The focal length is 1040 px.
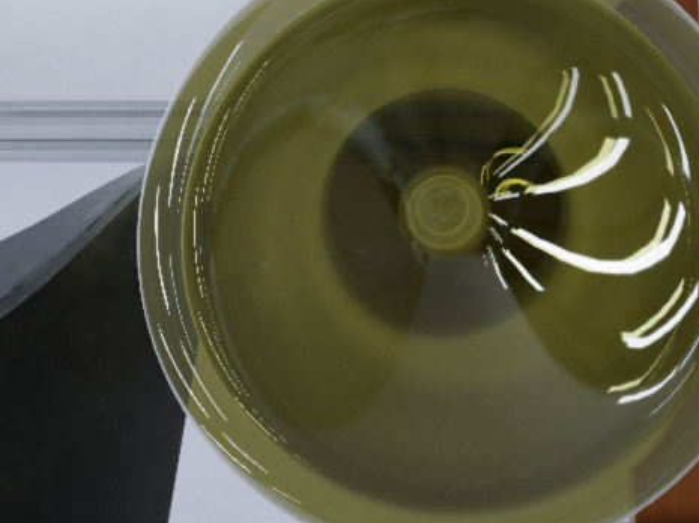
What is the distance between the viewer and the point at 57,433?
0.102 metres

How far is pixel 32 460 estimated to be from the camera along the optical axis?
0.318 ft

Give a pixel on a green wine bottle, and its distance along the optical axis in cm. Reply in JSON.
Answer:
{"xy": [543, 206], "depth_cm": 12.5}

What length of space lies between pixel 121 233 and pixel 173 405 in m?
0.029

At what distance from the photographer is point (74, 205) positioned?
123 mm

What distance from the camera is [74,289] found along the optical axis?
106 mm

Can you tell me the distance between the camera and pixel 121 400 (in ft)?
0.392

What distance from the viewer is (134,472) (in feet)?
0.407

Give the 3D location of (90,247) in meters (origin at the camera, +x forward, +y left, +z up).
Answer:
(0.111, 0.027, 0.002)

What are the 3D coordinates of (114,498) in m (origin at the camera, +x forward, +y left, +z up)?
(0.118, 0.026, -0.026)

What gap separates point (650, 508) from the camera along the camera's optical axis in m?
0.395

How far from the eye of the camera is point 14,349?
0.093 meters
